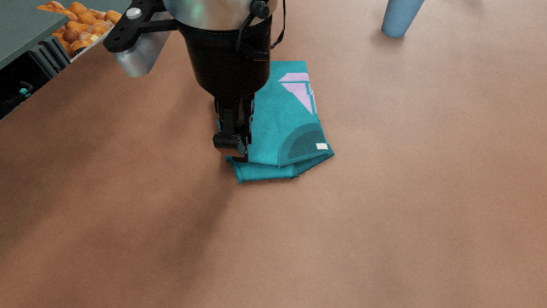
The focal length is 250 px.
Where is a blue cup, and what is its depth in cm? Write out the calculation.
Location: (407, 8)
Opposite edges: (387, 3), (418, 11)
Apparent span = sqrt((418 - 387)^2 + (11 - 3)^2) = 32 px
Physical span: about 7.0 cm
Distance = focal length * physical span / apparent span = 250 * 7.0 / 32 = 54.7 cm
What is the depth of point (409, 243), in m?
0.339
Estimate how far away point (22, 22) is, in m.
0.907
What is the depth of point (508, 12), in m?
0.720
